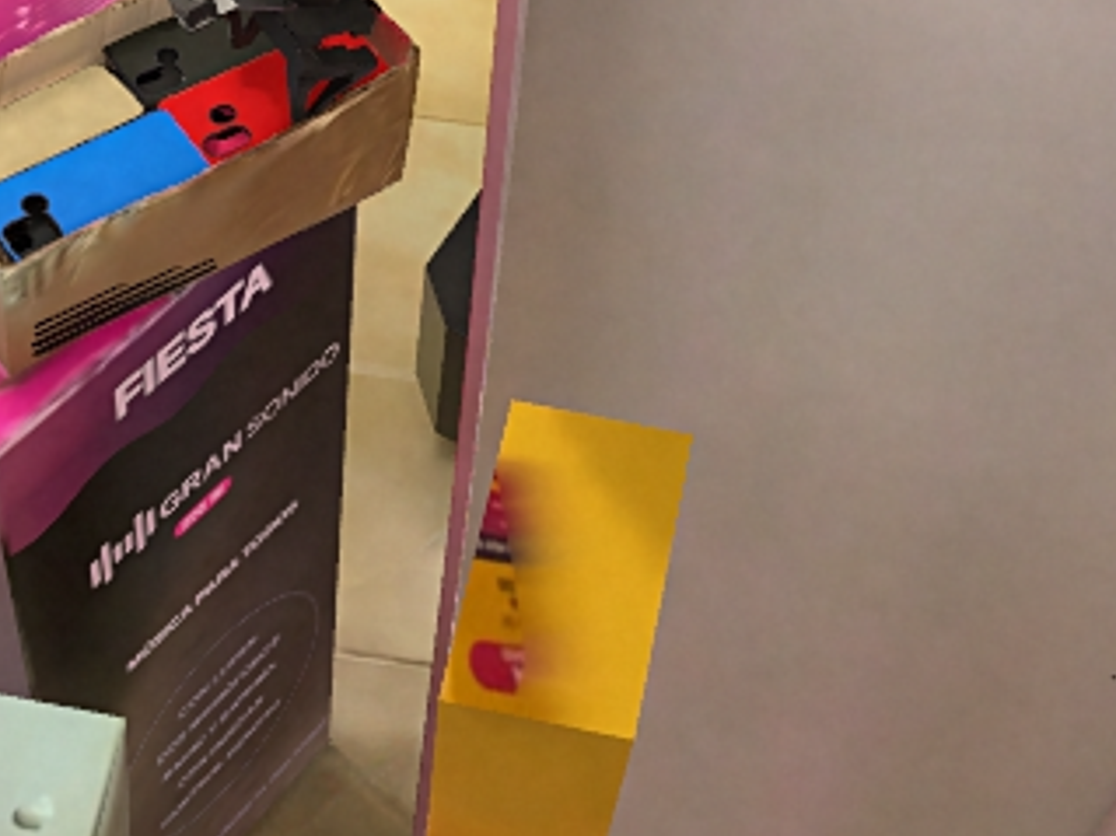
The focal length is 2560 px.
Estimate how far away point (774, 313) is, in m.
1.65
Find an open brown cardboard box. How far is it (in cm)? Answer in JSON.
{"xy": [176, 222], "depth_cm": 181.3}
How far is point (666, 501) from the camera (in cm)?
141.2
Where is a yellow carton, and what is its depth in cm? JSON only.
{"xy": [585, 533], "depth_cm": 139.8}
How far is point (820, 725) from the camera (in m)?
2.07
